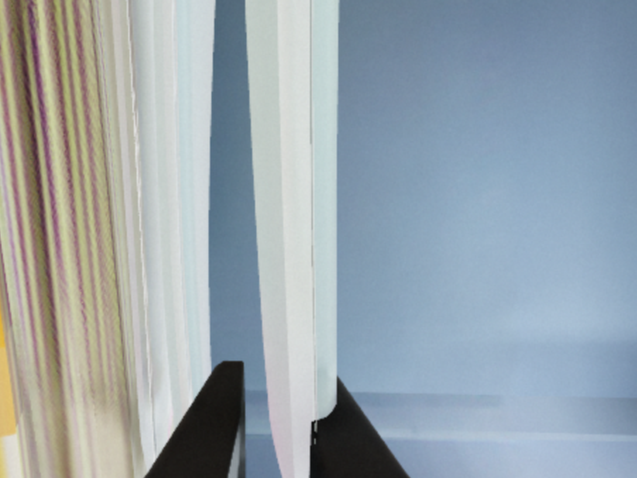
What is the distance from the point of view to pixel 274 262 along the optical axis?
0.085 metres

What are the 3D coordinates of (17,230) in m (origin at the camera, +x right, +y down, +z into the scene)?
(-0.067, -0.002, 0.207)

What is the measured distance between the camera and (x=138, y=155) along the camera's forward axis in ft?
0.661

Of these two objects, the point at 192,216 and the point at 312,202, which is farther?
the point at 192,216

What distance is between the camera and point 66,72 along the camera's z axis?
189 mm

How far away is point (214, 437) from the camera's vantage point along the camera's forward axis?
91 millimetres

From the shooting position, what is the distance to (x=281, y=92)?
0.246 ft

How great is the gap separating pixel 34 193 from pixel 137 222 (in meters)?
0.023

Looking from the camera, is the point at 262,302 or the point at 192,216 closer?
the point at 262,302

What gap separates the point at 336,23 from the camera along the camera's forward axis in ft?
0.247

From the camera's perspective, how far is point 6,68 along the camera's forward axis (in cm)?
19.0

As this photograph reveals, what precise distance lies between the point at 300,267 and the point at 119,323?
5.52 inches

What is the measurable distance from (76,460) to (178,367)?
0.183ft

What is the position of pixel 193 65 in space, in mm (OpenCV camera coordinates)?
(-26, -36, 195)

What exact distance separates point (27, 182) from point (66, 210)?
10 mm

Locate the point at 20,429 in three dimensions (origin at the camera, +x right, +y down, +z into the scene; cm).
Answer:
(-7.4, 4.7, 23.0)

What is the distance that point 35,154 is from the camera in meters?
0.198

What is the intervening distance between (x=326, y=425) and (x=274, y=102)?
0.115 ft

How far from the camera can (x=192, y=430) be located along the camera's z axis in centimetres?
9.2
